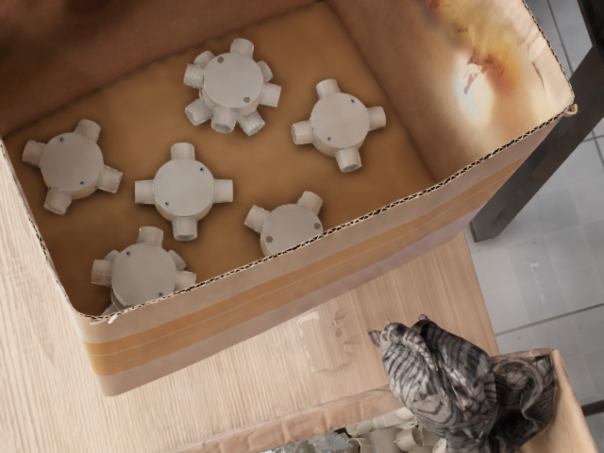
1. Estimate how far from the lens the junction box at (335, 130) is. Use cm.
About 117 cm.
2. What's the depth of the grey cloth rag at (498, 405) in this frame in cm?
About 101 cm.
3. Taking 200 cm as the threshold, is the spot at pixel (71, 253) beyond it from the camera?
No.
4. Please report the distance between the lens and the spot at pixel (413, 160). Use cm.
About 121 cm.
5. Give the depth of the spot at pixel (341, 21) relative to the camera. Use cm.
About 124 cm.
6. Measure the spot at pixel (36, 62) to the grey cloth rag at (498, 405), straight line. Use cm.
About 54 cm.
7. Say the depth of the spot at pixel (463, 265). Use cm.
About 131 cm.
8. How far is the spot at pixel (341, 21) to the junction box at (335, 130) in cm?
About 14 cm.
